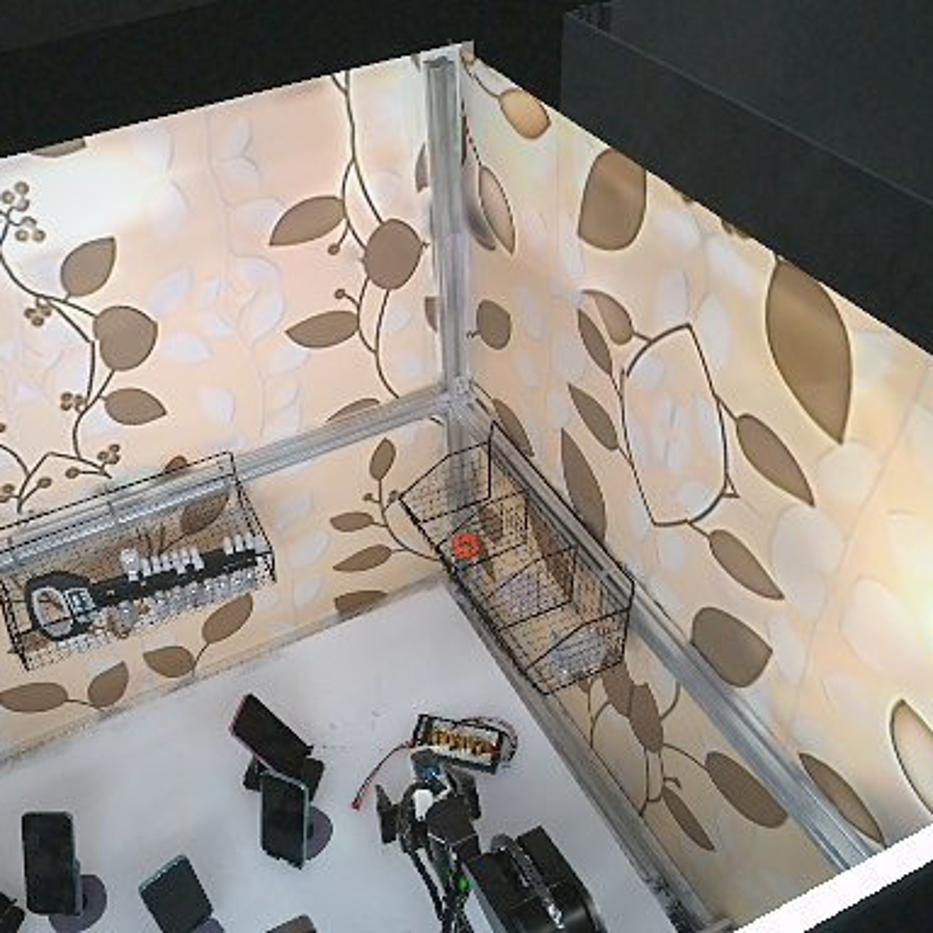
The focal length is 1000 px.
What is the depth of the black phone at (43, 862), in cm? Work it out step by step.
True size ~ 6.9 cm
Edge pixels: (24, 862), (74, 862)
Size in the image = 74 - 24 = 50 px
Distance from the camera = focal length * true size / size in the image = 1000 * 6.9 / 50 = 138.0 cm
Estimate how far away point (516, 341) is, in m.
1.335
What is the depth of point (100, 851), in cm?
148.3
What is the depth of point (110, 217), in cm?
118.5
